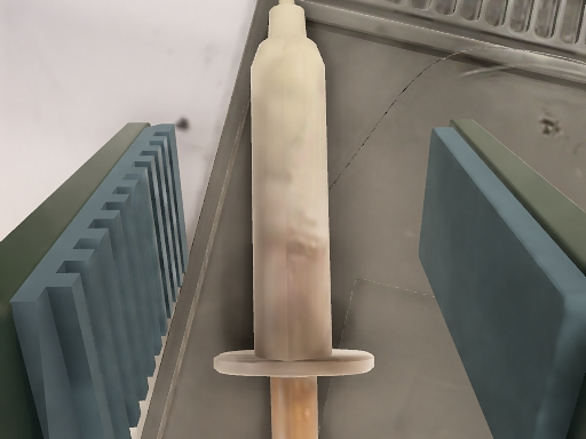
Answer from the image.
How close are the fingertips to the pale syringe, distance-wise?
About 3.6 centimetres.
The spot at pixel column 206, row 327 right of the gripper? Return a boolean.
False
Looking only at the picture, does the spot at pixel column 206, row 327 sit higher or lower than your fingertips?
Lower.
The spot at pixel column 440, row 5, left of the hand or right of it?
Right.
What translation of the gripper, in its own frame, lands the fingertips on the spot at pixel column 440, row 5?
Right: 3.7 centimetres; up: 2.2 centimetres; forward: 7.2 centimetres.
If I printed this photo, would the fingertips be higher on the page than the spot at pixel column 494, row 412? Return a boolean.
True.
